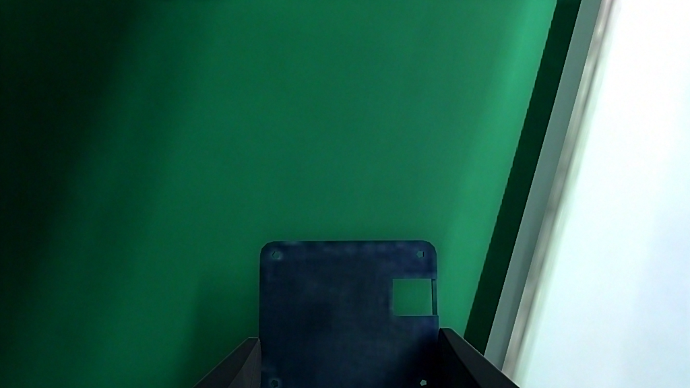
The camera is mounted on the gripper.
the spot at pixel (x=141, y=239) depth (from camera)	15.2 cm
the spot at pixel (x=689, y=195) depth value	13.3 cm
the spot at pixel (x=679, y=164) distance to camera	13.5 cm
real distance the spot at pixel (x=679, y=164) to the spot at pixel (x=631, y=292)	4.2 cm
